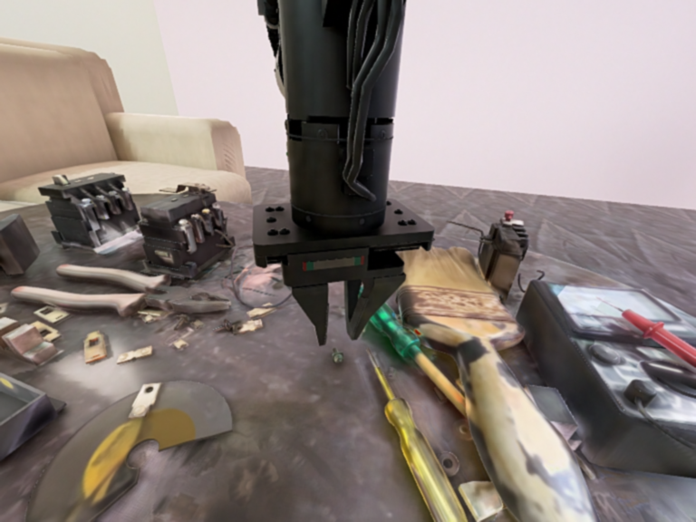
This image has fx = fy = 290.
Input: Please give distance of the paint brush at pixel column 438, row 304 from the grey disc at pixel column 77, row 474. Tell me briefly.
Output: approx 10.7 inches
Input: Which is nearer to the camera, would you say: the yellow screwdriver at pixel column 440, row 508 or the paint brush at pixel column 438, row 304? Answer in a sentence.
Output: The yellow screwdriver is nearer the lens.
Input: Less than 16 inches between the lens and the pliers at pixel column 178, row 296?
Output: yes
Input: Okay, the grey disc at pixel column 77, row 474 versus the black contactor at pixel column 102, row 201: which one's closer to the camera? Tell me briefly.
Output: Looks like the grey disc.
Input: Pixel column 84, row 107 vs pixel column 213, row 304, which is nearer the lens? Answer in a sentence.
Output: I'd say pixel column 213, row 304.
